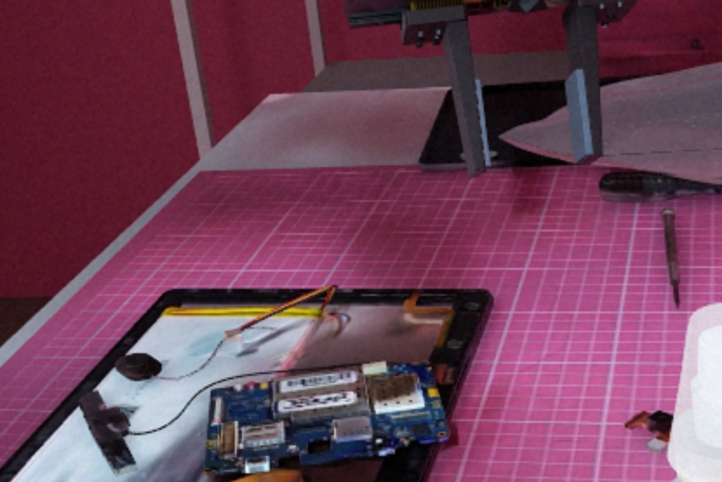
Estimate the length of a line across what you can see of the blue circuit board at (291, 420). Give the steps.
Physical size ≈ 9.2 cm
Edges: (207, 433), (439, 400)
Size in the image = √((439 − 207)² + (433 − 400)²) = 234 px
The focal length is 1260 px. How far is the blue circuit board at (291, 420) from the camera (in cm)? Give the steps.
Depth = focal length × physical size / size in the image = 1260 × 9.2 / 234 = 49.5 cm
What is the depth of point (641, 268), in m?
0.618
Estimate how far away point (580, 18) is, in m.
0.552
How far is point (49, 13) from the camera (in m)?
2.347
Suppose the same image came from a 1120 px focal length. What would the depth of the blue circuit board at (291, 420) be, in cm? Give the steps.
Depth = focal length × physical size / size in the image = 1120 × 9.2 / 234 = 44.0 cm
